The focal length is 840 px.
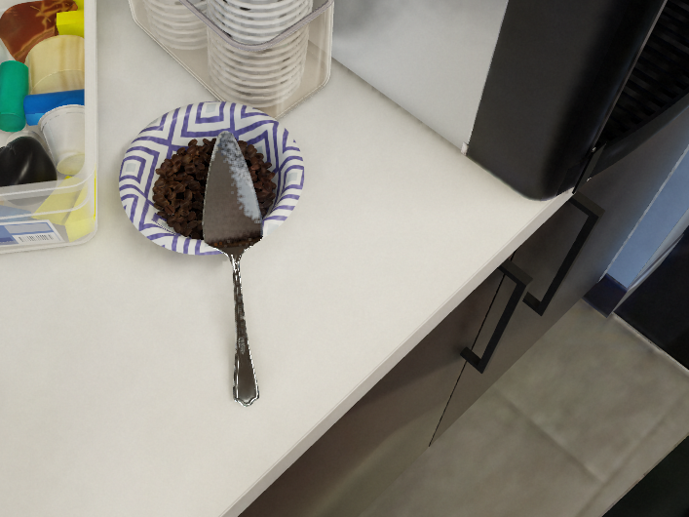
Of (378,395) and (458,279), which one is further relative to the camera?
(378,395)

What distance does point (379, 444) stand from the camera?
99.9cm

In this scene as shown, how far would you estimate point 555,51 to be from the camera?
0.59m

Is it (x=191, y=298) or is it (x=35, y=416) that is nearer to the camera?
(x=35, y=416)

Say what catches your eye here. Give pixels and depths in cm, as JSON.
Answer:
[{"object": "patterned paper bowl", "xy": [139, 194], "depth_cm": 67.3}, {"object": "metal cake server", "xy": [234, 209], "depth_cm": 65.7}]

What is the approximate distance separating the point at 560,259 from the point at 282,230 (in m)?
0.48

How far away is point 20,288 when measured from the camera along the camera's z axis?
2.174 feet

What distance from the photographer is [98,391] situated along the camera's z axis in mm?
623

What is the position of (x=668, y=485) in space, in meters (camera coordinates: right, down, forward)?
(0.225, 0.160, 0.620)

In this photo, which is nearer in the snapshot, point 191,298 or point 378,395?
point 191,298

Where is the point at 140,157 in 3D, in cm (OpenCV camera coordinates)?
(-17.0, -8.4, 68.6)

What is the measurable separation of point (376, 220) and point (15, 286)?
304 millimetres

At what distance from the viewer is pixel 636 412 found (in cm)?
154.4

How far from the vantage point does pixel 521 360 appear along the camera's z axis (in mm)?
1582

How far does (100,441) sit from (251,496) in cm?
11.9

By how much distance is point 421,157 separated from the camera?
0.74 m

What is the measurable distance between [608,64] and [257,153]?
28.2 cm

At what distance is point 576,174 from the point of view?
70.4cm
